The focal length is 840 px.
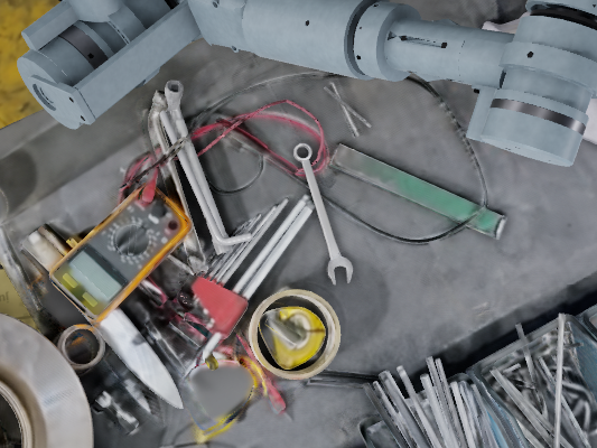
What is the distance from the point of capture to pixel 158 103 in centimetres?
87.5

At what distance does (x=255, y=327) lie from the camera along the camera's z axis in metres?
0.840

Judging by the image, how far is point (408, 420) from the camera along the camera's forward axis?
83.5 cm

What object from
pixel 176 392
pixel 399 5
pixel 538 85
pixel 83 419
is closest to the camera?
pixel 538 85

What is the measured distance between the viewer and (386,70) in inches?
20.31

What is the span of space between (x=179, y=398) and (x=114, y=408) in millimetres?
67

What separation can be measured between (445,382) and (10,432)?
43.1 centimetres

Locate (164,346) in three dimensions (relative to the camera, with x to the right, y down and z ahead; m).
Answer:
(-0.139, 0.127, 0.868)

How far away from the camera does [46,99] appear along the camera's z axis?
63.2 centimetres

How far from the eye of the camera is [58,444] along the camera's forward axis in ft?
2.588

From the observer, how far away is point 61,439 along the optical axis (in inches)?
31.08

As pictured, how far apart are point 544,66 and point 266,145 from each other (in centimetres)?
50.7

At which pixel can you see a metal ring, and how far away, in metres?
[99, 336], 0.852 metres

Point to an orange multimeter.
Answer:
[136,230]

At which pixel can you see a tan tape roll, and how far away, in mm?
(325,308), 856 mm

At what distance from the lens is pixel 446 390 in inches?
33.25

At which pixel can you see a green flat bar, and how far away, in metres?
(397, 178), 0.915 metres

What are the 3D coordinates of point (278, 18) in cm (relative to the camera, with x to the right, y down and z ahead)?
(-1.3, -13.5, 55.4)

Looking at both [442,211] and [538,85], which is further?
[442,211]

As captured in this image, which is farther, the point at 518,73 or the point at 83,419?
the point at 83,419

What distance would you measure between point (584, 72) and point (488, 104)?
59mm
